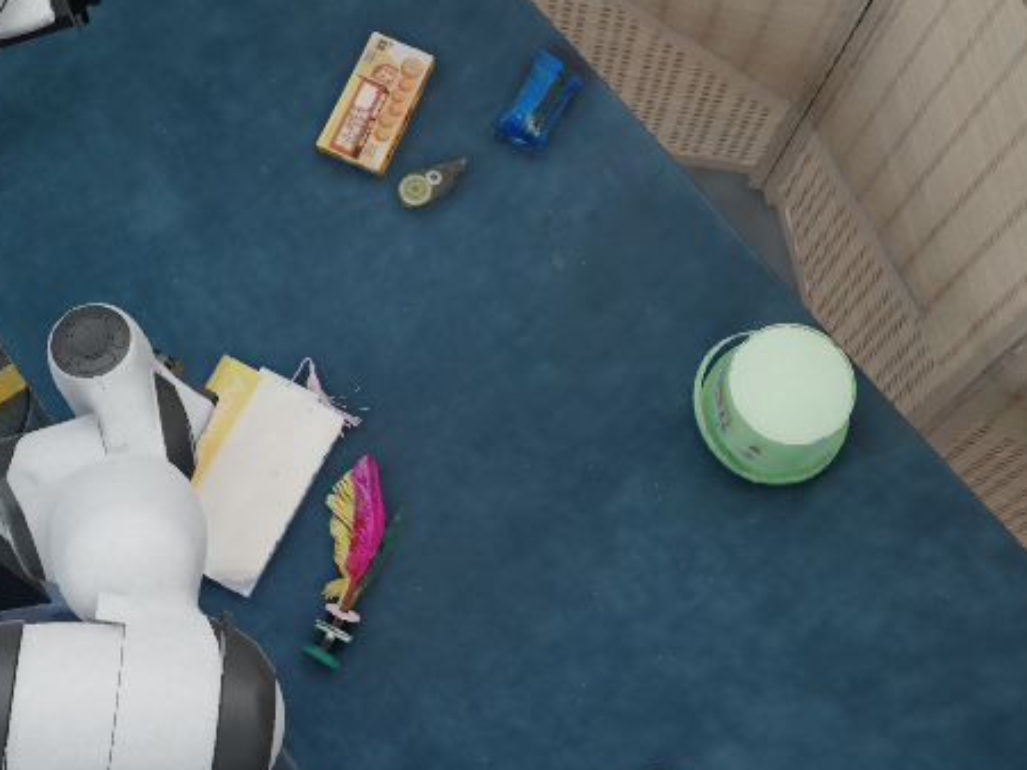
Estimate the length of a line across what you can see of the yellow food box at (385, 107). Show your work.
Physical span ~ 7.8 cm
Edges: (345, 89), (409, 118)
Span in the image = sqrt((409 - 345)**2 + (118 - 89)**2) = 70 px
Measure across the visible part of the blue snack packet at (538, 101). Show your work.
Physical span ~ 10.4 cm
Edges: (514, 143), (562, 63)
Span in the image = sqrt((562 - 514)**2 + (143 - 63)**2) = 93 px
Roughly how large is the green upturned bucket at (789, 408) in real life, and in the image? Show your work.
Physical span ~ 15.4 cm
Edges: (694, 404), (853, 404)
Span in the image = 853 - 694 = 159 px
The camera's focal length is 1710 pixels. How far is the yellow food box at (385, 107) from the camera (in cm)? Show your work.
Distance = focal length * physical span / span in the image = 1710 * 7.8 / 70 = 190.5 cm
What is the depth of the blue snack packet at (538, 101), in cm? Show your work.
Distance = focal length * physical span / span in the image = 1710 * 10.4 / 93 = 191.2 cm
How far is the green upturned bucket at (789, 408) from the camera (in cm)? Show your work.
Distance = focal length * physical span / span in the image = 1710 * 15.4 / 159 = 165.6 cm
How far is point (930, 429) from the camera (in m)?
2.112
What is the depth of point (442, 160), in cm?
188.3
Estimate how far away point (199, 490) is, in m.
1.754
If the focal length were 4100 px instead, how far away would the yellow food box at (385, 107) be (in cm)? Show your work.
Distance = focal length * physical span / span in the image = 4100 * 7.8 / 70 = 456.9 cm
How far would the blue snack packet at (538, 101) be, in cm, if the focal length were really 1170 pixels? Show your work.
Distance = focal length * physical span / span in the image = 1170 * 10.4 / 93 = 130.8 cm
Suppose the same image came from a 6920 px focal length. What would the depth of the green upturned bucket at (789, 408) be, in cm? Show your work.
Distance = focal length * physical span / span in the image = 6920 * 15.4 / 159 = 670.2 cm
